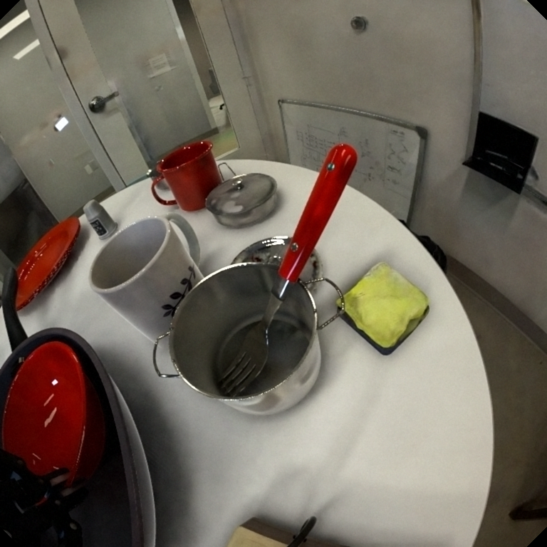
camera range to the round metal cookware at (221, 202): 30.7 cm
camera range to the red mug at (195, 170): 32.1 cm
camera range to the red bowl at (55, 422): 17.5 cm
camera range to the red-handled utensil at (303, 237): 14.3 cm
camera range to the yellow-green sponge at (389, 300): 18.7 cm
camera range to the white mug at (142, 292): 16.1 cm
